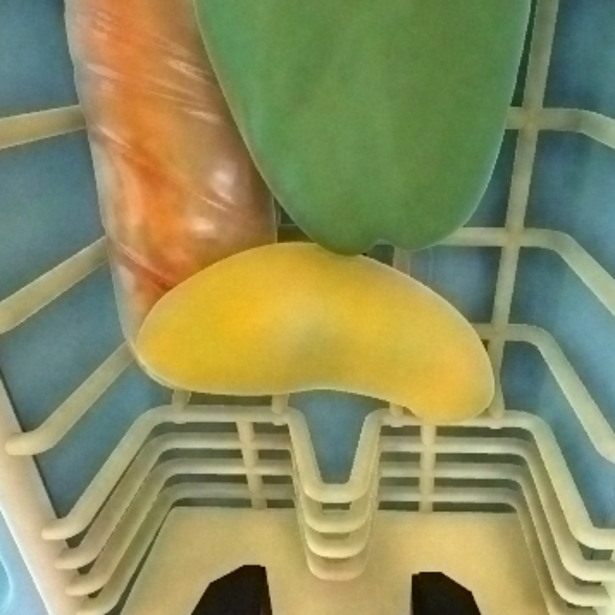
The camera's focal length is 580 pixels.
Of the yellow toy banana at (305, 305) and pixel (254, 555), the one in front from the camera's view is the yellow toy banana at (305, 305).
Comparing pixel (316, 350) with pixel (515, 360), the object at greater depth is pixel (515, 360).
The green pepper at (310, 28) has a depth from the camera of 8 cm.
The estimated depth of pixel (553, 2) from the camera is 12 cm.
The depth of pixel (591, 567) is 11 cm.
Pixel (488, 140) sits 9 cm from the camera.
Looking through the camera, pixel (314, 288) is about 10 cm away.
